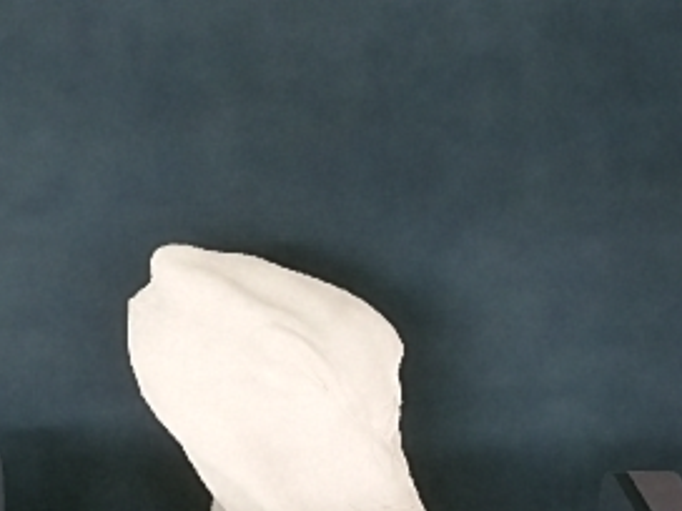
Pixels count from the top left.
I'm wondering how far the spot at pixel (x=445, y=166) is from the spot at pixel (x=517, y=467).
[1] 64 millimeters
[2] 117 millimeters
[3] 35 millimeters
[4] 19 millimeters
[3] 35 millimeters
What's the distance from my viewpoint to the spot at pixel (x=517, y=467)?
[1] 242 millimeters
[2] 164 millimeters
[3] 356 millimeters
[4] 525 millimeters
[2] 164 millimeters
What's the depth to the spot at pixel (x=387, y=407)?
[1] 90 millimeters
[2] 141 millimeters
[2] 141 millimeters
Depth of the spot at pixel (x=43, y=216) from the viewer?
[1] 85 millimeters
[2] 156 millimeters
[2] 156 millimeters
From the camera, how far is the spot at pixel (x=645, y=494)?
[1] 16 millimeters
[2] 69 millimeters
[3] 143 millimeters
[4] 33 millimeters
[3] 143 millimeters
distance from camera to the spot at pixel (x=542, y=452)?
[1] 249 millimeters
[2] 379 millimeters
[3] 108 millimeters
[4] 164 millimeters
[4] 164 millimeters
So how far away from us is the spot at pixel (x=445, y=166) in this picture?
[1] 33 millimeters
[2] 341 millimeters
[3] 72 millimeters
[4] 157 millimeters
[4] 157 millimeters
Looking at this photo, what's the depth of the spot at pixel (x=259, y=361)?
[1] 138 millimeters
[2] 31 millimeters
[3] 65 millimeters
[1] 138 millimeters
